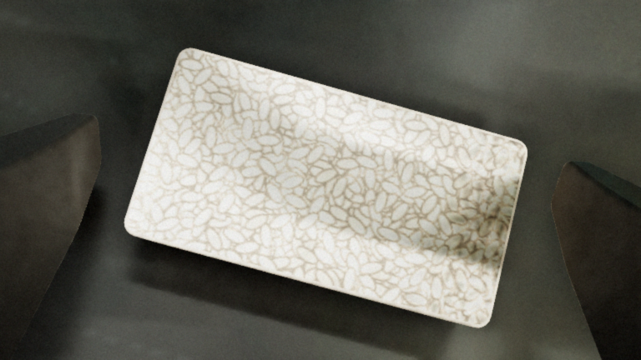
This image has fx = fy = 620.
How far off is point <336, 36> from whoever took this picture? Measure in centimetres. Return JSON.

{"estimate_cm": 14.1}

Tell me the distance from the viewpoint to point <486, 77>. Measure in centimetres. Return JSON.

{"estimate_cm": 14.2}

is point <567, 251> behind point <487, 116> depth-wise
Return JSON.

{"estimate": false}

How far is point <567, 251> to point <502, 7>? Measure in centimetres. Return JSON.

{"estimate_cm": 6.4}

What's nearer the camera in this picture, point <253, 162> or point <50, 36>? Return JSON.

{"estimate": "point <253, 162>"}

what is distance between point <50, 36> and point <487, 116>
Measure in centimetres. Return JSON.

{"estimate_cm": 9.9}

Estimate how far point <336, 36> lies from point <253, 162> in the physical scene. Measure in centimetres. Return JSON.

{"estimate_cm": 4.4}

